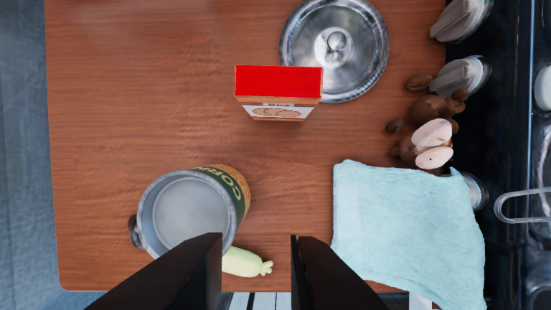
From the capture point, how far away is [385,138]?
15.7 centimetres

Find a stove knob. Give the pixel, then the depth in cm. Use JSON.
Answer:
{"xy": [448, 74], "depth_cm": 13.4}

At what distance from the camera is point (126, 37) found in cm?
15.9

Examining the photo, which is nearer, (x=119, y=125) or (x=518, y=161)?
(x=518, y=161)

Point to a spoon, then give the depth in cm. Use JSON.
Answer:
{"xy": [254, 265], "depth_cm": 14.9}

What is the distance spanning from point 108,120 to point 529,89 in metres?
0.343

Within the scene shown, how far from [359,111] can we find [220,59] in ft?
0.468

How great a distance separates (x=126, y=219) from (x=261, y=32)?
0.749ft

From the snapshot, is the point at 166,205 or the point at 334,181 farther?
the point at 334,181

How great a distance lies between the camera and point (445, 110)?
132 millimetres

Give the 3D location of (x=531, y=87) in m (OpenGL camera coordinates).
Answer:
(0.177, 0.046, -0.113)

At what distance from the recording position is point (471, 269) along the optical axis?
0.119 metres

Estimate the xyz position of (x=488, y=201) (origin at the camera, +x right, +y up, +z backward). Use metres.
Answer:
(0.161, -0.035, -0.123)

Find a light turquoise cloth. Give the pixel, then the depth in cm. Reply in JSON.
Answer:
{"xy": [393, 246], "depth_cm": 14.6}

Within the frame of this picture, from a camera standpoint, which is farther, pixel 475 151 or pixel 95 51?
pixel 95 51

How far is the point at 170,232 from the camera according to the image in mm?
115

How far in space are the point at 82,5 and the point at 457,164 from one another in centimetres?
38.0

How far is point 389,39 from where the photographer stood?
15.3 centimetres

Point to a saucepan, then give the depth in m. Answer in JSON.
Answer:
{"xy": [498, 209], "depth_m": 0.078}

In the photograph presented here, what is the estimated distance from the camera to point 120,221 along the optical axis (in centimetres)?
16.6

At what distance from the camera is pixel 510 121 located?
114mm
